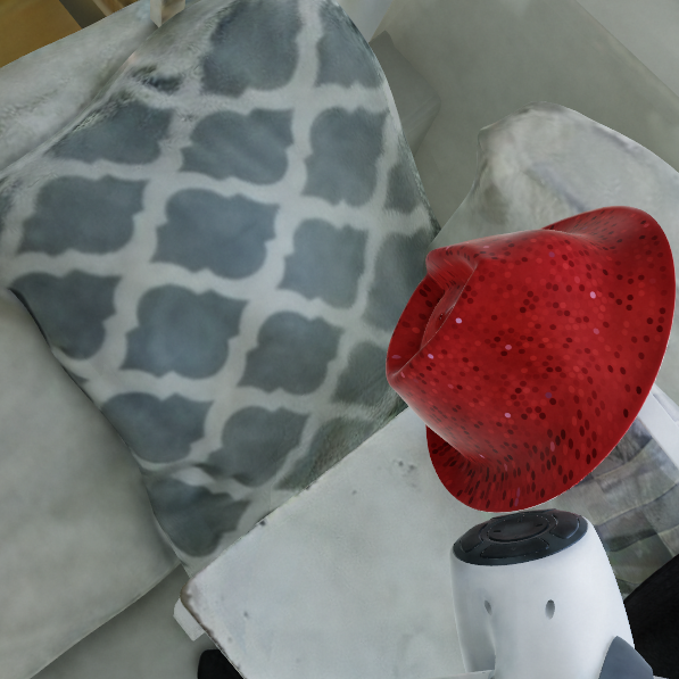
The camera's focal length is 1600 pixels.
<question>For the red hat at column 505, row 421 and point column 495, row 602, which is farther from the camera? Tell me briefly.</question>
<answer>The more distant is the red hat at column 505, row 421.</answer>
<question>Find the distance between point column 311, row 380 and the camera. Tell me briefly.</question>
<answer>Estimated at 53 inches.</answer>
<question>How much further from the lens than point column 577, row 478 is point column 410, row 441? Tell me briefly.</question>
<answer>About 9 inches further away.</answer>
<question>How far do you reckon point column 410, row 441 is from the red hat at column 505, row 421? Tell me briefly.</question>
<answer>Roughly 8 inches in a straight line.</answer>
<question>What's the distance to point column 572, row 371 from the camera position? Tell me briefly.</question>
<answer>That's 37 inches.</answer>
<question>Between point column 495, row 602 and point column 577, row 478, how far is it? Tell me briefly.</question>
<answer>About 9 inches.</answer>
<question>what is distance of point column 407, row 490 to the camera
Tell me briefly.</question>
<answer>Close to 47 inches.</answer>
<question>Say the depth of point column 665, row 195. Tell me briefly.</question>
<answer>Around 48 inches.</answer>
